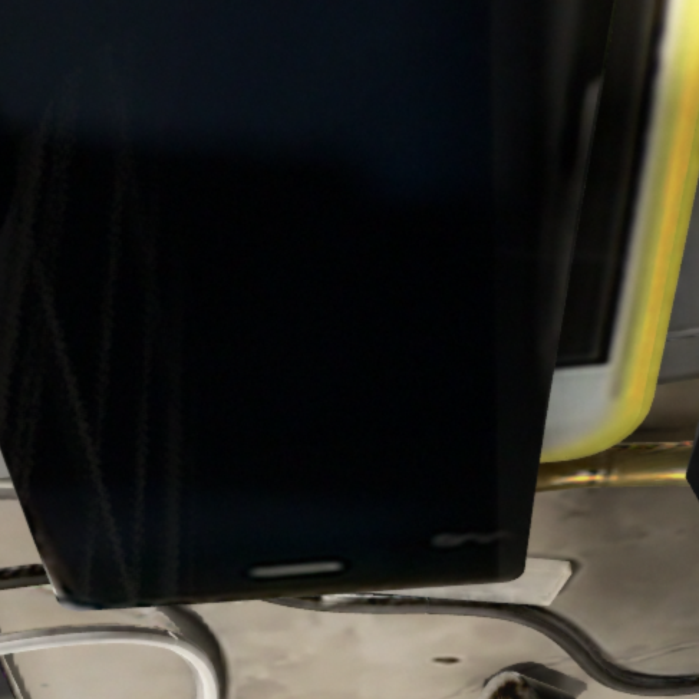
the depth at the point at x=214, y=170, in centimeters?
about 12.6 cm
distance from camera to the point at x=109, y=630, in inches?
about 8.2 in
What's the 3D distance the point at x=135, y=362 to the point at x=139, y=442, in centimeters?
about 1.4 cm
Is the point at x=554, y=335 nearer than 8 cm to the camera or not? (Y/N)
N
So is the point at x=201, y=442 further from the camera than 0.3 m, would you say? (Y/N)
N
